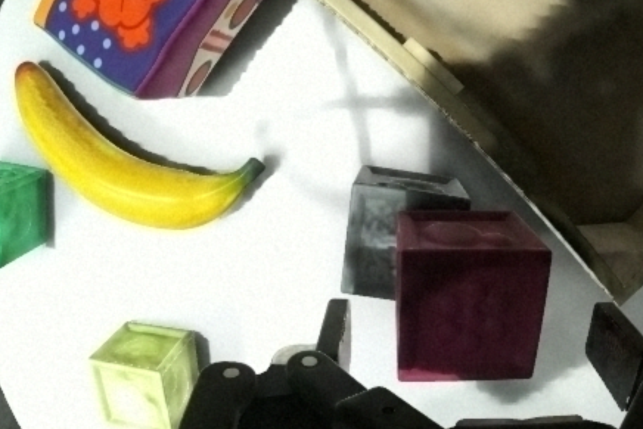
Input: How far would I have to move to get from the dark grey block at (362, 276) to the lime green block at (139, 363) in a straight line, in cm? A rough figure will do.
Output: 15
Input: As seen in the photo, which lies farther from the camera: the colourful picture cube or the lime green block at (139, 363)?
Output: lime green block
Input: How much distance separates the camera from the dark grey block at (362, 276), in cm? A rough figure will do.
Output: 23
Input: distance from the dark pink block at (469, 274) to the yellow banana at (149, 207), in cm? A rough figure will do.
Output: 17
